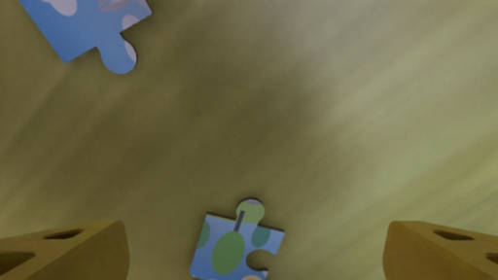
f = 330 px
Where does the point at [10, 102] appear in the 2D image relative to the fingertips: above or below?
Above
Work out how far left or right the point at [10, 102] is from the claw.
Left: 0.104 m
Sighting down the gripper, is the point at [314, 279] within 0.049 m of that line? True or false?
False
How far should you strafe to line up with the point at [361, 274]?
Right: 0.061 m
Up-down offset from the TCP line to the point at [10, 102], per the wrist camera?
Up: 0.010 m
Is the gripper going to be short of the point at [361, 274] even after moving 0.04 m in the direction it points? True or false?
True
